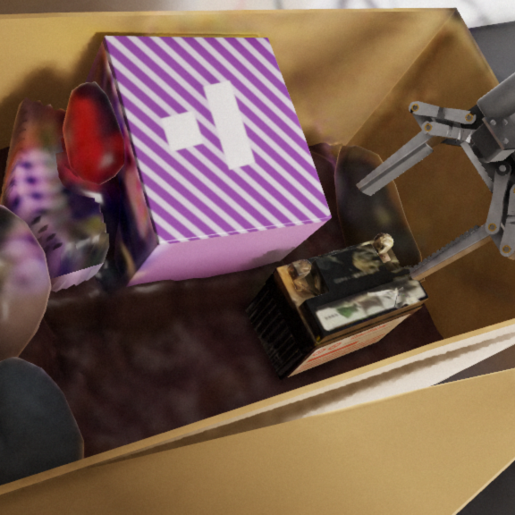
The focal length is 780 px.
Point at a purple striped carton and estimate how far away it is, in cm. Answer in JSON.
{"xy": [183, 195], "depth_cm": 54.3}
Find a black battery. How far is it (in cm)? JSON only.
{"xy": [308, 326], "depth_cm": 60.3}
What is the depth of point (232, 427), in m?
0.46
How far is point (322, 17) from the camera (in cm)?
65.5
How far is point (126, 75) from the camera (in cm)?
55.3
